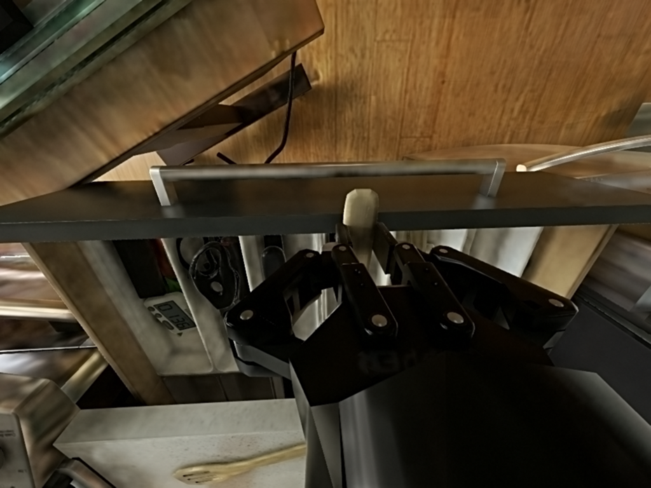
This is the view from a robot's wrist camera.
* **dist the wooden utensil at (x=189, y=478) to the utensil drawer at (x=285, y=209):** 40.5 centimeters
* **farther object (the wooden utensil at (x=189, y=478) | the utensil drawer at (x=285, y=209)):** the wooden utensil
* **depth separation the surface at (x=302, y=344) to the surface at (x=381, y=230):** 7.6 centimeters
* **the surface at (x=167, y=145) depth from viewpoint:** 46.2 centimeters
* **the surface at (x=230, y=142) camera depth:** 93.3 centimeters
* **larger camera distance the surface at (x=487, y=28) or the surface at (x=314, y=256):** the surface at (x=487, y=28)
